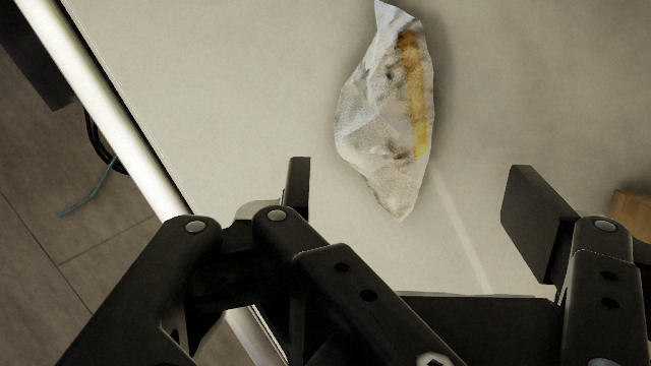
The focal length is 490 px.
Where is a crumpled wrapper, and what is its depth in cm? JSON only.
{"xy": [379, 123], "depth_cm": 19.4}
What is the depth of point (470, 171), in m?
0.228
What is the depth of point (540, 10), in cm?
20.8
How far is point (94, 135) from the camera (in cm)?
107.8
